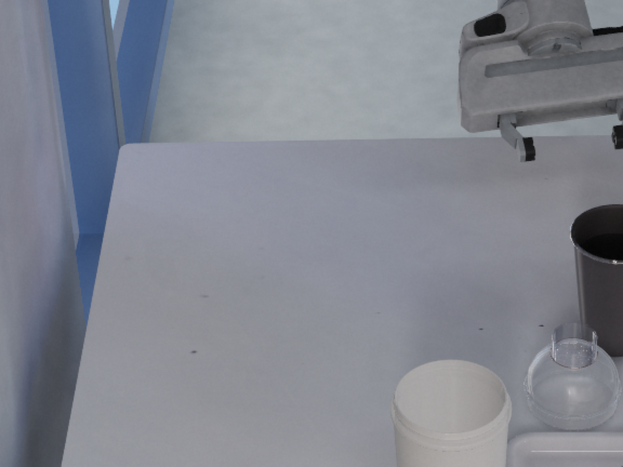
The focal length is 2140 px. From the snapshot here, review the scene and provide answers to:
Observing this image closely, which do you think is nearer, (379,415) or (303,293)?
(379,415)

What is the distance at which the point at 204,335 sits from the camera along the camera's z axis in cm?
206.4

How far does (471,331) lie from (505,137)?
0.618 ft

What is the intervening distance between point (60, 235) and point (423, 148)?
0.402 meters

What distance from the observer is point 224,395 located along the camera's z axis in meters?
1.993

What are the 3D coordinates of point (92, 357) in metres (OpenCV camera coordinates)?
(-0.210, 0.119, 2.045)

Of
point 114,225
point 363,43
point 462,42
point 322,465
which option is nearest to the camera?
point 322,465

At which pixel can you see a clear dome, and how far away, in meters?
[581,373], 1.914 meters

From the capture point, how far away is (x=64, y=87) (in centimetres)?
319.6

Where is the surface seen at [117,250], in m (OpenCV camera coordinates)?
(-0.198, 0.017, 2.180)

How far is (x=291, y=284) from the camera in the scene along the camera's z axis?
2122mm

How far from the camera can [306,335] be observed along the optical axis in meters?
2.057

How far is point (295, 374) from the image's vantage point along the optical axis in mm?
2012

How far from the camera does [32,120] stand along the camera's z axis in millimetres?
2070

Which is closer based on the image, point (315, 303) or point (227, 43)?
point (315, 303)

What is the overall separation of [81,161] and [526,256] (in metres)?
1.277

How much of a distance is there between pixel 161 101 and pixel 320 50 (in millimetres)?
318

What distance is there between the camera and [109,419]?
1972 millimetres
